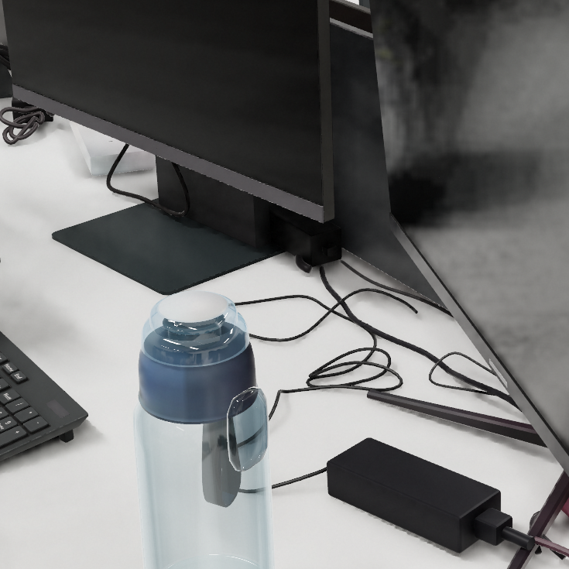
<question>Please verify whether the lens is less than 200cm from the spot at pixel [515, 501]. Reply YES or NO.</question>
<answer>YES</answer>
<question>Does the camera see the clear water bottle at [227, 567] from a shorter distance than the loose black cables at [317, 371]? Reply YES or NO.</question>
<answer>YES</answer>
<question>So how far away from us is the black power adapter at [471, 504] in this picture (cm)? Just the number.</question>
<answer>108.6</answer>
<question>What's the camera's distance to the spot at pixel [558, 121] (cm)? Just the number.</question>
<answer>88.0</answer>
<question>How far is the spot at pixel [117, 515] from where the picture was taken (cm)? Just the number.</question>
<answer>115.6</answer>
